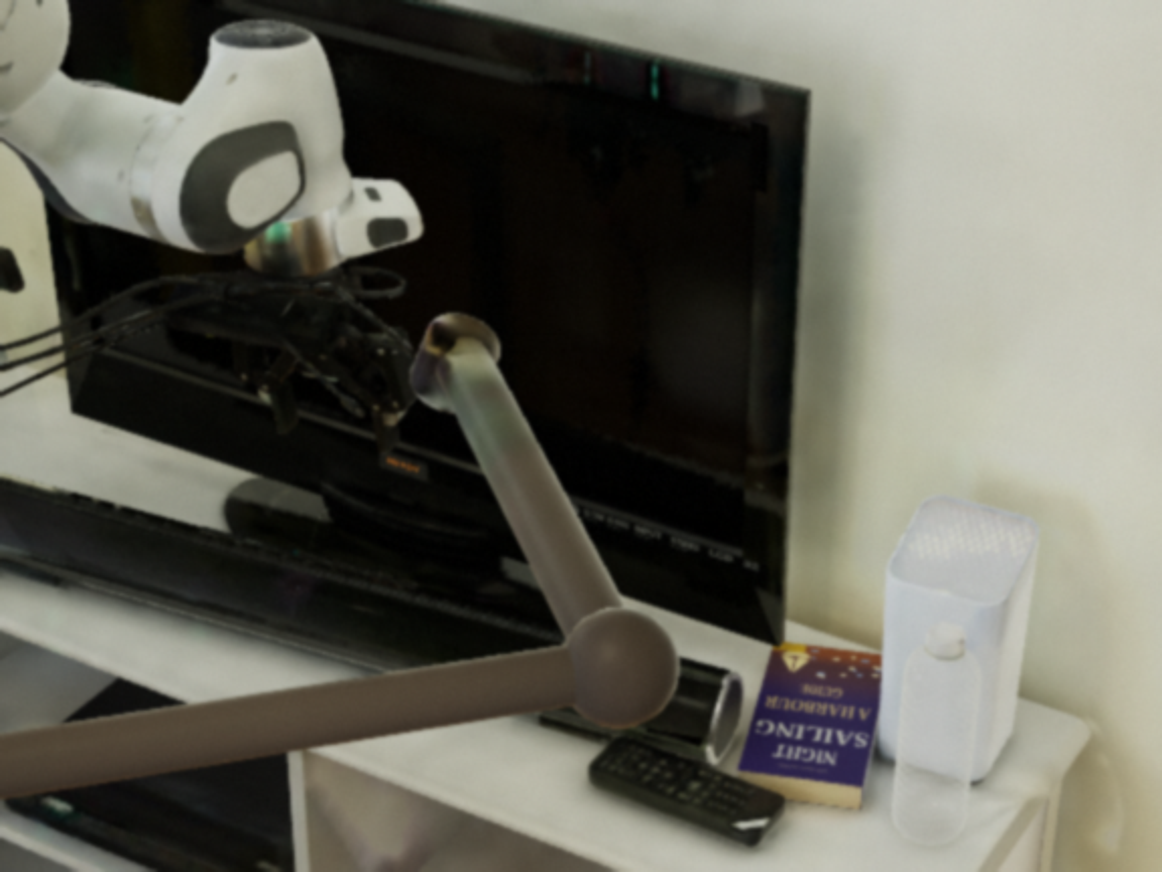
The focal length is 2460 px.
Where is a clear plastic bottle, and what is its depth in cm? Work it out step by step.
Location: (931, 751)
Opposite edges: (897, 742), (974, 749)
Size in pixels = √((974 - 897)² + (749 - 742)²) = 77 px
Real size ≈ 6.0 cm
Distance from the camera = focal length × real size / size in pixels = 2460 × 6.0 / 77 = 191.7 cm
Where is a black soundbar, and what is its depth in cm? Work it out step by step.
Location: (303, 596)
Opposite edges: (262, 635), (285, 549)
Size in pixels = √((285 - 262)² + (635 - 549)²) = 89 px
Real size ≈ 7.8 cm
Distance from the camera = focal length × real size / size in pixels = 2460 × 7.8 / 89 = 215.6 cm
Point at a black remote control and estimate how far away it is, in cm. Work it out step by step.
Location: (755, 818)
Opposite edges: (595, 757), (776, 825)
Size in pixels = √((776 - 595)² + (825 - 757)²) = 193 px
Real size ≈ 16.4 cm
Distance from the camera = focal length × real size / size in pixels = 2460 × 16.4 / 193 = 209.0 cm
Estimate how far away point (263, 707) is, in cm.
100.2
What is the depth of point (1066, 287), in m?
1.98
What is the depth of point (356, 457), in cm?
227.4
